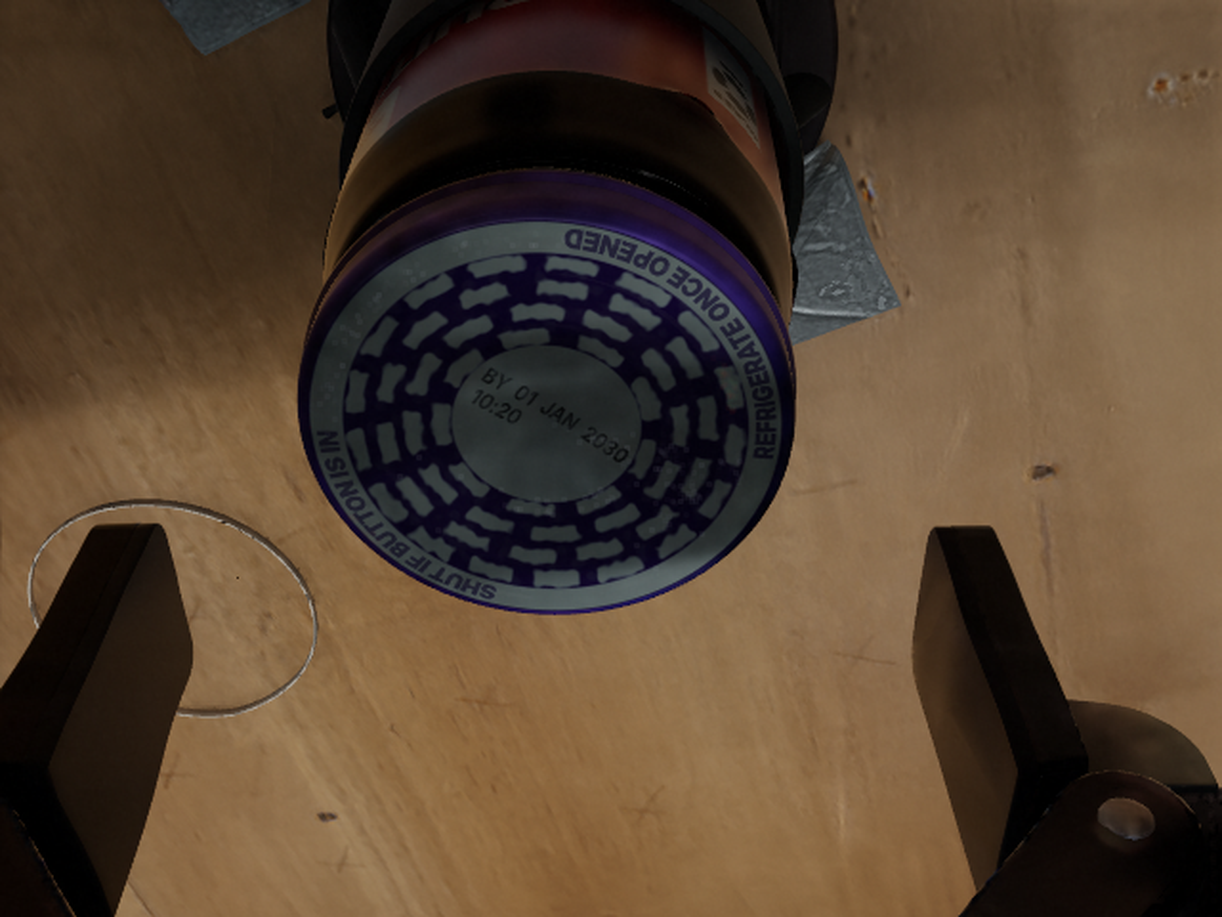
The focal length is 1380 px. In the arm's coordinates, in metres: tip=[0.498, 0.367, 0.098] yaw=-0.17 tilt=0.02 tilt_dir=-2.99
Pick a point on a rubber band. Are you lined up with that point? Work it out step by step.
Rubber band: pixel (90, 511)
Where the gripper would land: (558, 422)
Offset right in the picture ≈ -0.132 m
Offset up in the picture ≈ -0.120 m
Picture right, in the arm's axes = (cos(yaw), sin(yaw)) = (cos(-0.17), sin(-0.17)) = (0.986, -0.169)
Picture up, in the arm's axes = (-sin(yaw), cos(yaw)) = (0.169, 0.986)
Move = offset right × picture right + offset up × picture up = -0.132 × (0.986, -0.169) + (-0.120) × (0.169, 0.986) = (-0.150, -0.096) m
New position = tip + move = (0.498, 0.367) + (-0.150, -0.096) = (0.348, 0.271) m
Distance to move = √((-0.150)² + (-0.096)²) = 0.178 m
Lined up (within 0.02 m)? 0.178 ≥ 0.02, so no
